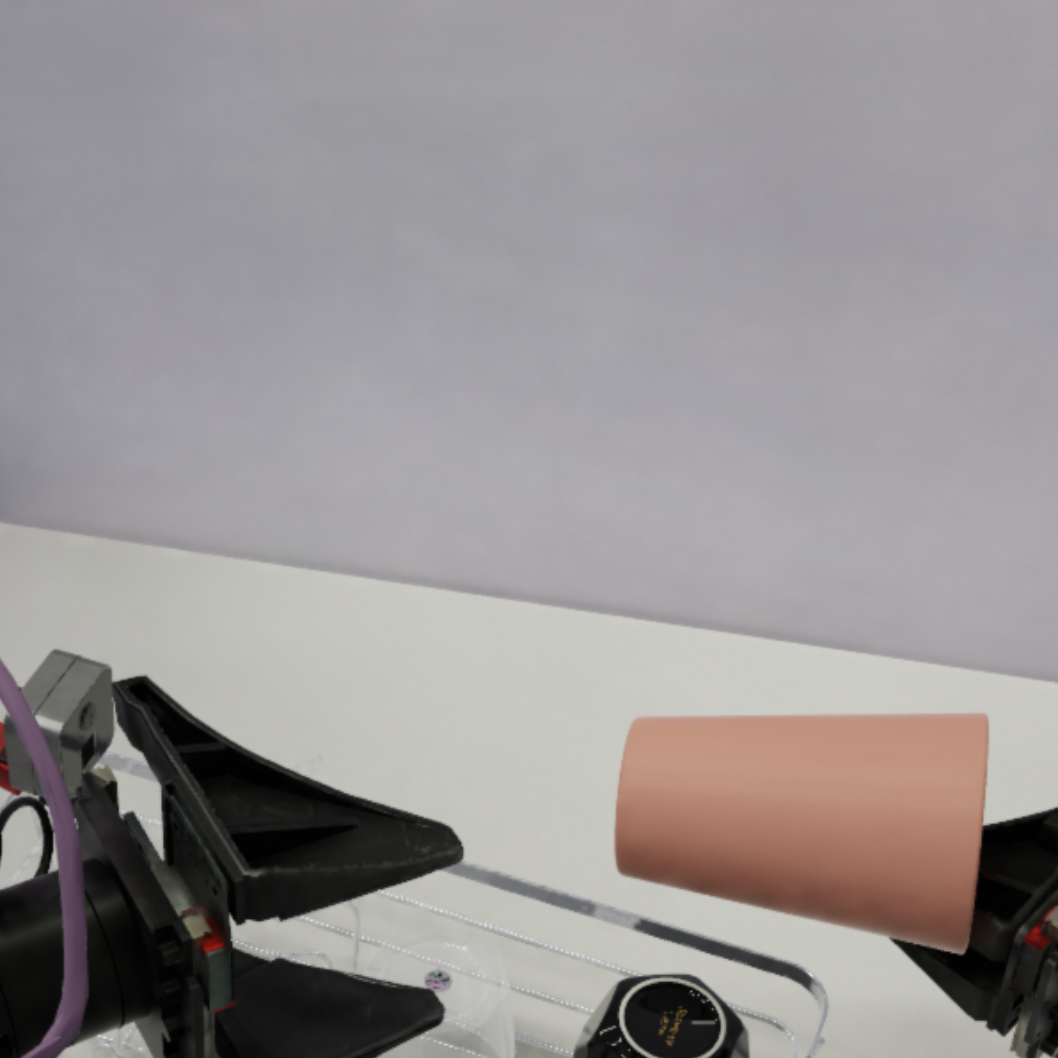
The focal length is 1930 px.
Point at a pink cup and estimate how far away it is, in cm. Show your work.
Location: (709, 815)
Opposite edges: (617, 798), (981, 835)
Apparent size = sqrt((981 - 617)^2 + (835 - 798)^2) = 366 px
Physical size ≈ 12.8 cm
Depth = focal length * physical size / apparent size = 1930 * 12.8 / 366 = 67.5 cm
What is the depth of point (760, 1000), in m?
1.014
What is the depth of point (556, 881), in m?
1.068
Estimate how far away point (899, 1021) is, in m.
1.008
